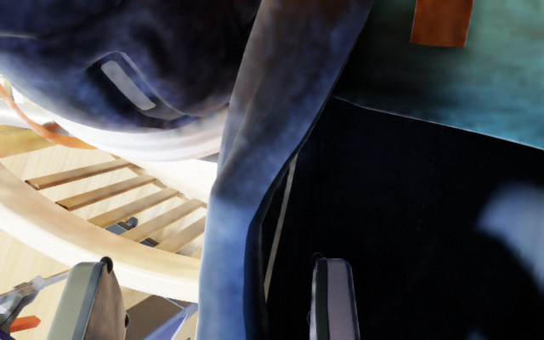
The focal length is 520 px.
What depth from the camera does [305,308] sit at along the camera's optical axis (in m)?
0.16

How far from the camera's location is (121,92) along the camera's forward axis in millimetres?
103

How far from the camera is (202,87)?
113 millimetres

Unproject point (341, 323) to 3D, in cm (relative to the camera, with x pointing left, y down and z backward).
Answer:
(-1.1, 2.4, -8.1)

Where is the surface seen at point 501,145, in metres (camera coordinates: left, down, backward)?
(-0.064, -0.007, -0.144)

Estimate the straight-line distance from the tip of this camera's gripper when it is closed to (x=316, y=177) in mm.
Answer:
62

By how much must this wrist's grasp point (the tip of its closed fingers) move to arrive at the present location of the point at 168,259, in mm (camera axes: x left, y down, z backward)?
(103, 76, -473)

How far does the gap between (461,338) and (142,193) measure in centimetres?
137.2

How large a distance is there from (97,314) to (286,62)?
5.1cm

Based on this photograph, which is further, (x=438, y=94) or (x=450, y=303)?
(x=450, y=303)

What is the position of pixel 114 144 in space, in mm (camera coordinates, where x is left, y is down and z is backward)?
(45, -7, -149)

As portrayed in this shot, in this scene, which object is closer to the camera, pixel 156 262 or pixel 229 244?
pixel 229 244

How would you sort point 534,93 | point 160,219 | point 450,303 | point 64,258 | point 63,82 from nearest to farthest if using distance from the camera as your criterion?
point 534,93 < point 63,82 < point 450,303 < point 64,258 < point 160,219

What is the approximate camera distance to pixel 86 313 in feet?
0.27

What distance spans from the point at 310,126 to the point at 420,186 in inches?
3.59

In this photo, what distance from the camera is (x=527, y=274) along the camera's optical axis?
5.63 inches

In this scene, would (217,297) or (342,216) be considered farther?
(342,216)

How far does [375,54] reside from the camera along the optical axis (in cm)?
7.2

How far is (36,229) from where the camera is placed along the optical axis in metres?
0.56

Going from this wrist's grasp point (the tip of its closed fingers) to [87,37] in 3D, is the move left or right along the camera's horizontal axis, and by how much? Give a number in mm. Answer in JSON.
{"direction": "left", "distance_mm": 19}

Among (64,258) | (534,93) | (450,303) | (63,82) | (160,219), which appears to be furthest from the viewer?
(160,219)

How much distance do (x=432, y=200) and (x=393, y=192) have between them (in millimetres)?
11

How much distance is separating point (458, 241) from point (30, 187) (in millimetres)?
590

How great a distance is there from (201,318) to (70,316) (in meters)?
0.02

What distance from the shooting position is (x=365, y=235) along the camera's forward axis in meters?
0.15

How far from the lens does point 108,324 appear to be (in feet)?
0.30

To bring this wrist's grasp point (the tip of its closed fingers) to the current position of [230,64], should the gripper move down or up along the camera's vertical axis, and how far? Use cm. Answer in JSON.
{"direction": "up", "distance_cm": 4.6}
